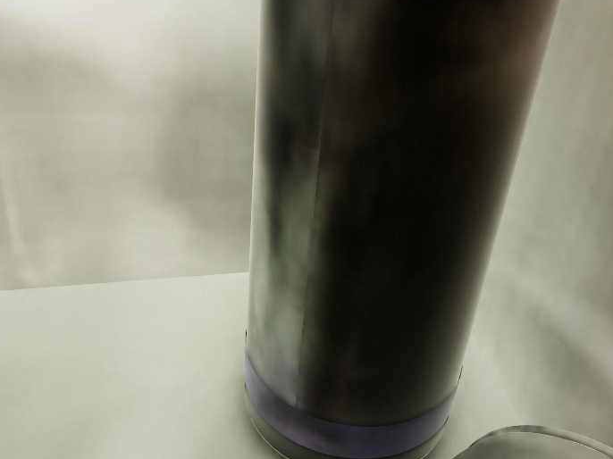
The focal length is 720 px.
Is the point at 126,215 or the black flask at 349,129 the nearer one? Reply in plain English.
When the point at 126,215 and the black flask at 349,129 are compared by distance to the camera, the closer is the black flask at 349,129.
Measure how much further back the point at 521,406 is relative to the point at 320,254. Reply in plain English.
Along the depth axis, the point at 521,406 lies beyond the point at 320,254 by 6.9 cm.
Which of the point at 29,51 and the point at 424,76 is at the front, depth-wise? Reply in plain English.
Of the point at 29,51 and the point at 424,76, nearest the camera position is the point at 424,76.
Of the point at 103,258 and the point at 298,414, is the latter farther from the camera? Reply YES or NO.
NO.
I'd like to know the distance between the point at 29,51 and the black flask at 349,129. Reply in plain English.
The distance of the point at 29,51 from the black flask at 349,129 is about 12.8 cm.
The point at 424,76 from the point at 126,215, distance? Reply in plain English.
The vector from the point at 424,76 to the point at 126,215 has a length of 15.8 cm.
How much is the distance from the point at 521,406 to the point at 320,254? Reply in plain English.
As the crow flies, the point at 521,406 to the point at 320,254 is 11.1 cm.
